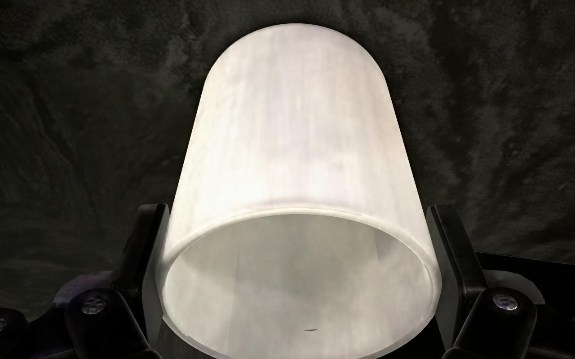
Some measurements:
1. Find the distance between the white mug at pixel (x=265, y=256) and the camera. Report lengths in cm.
19.9
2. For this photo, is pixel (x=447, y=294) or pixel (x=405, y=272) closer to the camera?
pixel (x=447, y=294)
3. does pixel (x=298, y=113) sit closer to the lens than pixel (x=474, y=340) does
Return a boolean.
false
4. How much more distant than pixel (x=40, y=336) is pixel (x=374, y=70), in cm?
6.6
